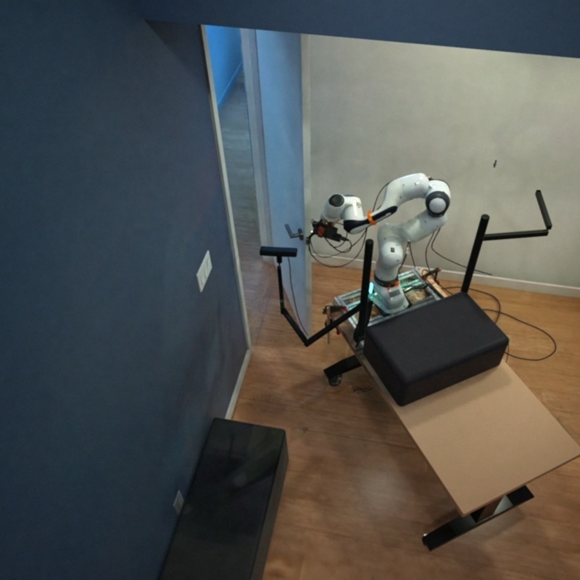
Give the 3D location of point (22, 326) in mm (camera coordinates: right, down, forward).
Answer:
(-620, 83, 1299)

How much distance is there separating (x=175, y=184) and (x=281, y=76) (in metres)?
0.91

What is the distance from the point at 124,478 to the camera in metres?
1.98

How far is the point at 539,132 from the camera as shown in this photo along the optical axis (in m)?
3.08

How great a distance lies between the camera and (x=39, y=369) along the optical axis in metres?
1.39

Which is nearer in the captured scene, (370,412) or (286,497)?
(286,497)

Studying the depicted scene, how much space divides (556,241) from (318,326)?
5.323 feet

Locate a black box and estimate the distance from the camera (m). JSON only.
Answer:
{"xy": [238, 550], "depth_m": 2.490}

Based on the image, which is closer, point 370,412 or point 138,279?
point 138,279

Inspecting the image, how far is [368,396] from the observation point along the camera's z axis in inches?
133.60

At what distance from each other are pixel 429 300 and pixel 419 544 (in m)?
1.23

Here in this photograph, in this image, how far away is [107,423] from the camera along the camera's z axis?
70.31 inches

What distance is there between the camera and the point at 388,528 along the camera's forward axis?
9.406ft

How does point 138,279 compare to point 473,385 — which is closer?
point 138,279

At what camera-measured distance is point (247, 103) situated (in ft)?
10.73

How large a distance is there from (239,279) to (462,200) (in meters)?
1.50

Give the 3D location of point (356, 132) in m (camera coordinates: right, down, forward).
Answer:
(0.394, -0.935, 3.330)

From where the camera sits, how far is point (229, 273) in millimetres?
2937
